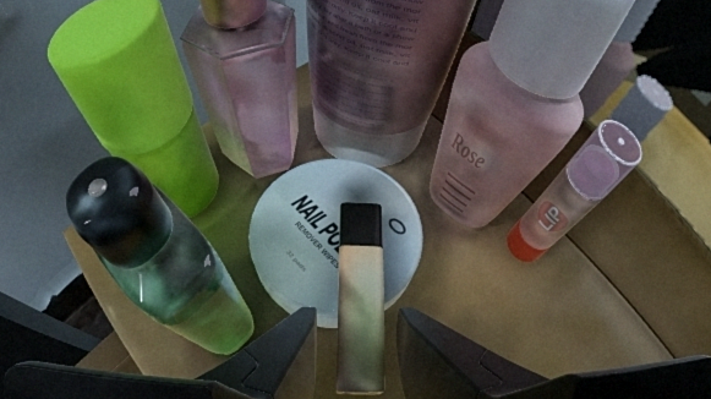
Compared with the fingertips, the pink perfume bottle at (264, 52) sits off to the side by twenty-six millimetres left.
The up/down move of the end effector in its own frame that lines it up with the pink perfume bottle at (264, 52) is seventy-five millimetres up.
To line up with point (466, 120), the gripper must shift right.
Going by the hand-eye camera, the hand must shift toward point (466, 120) up.
